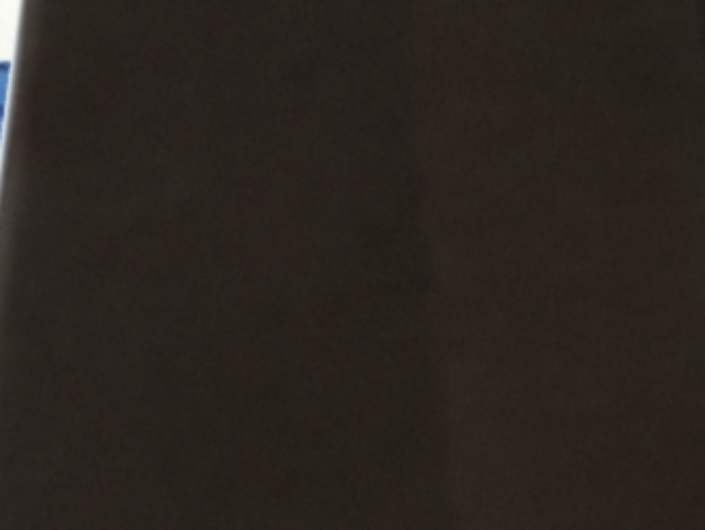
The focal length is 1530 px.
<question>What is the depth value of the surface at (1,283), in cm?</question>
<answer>The surface at (1,283) has a depth from the camera of 8.9 centimetres.</answer>
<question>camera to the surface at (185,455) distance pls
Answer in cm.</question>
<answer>Measured from the camera, the surface at (185,455) is 8.4 centimetres away.</answer>
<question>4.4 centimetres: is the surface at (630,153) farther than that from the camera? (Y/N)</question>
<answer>Y.</answer>
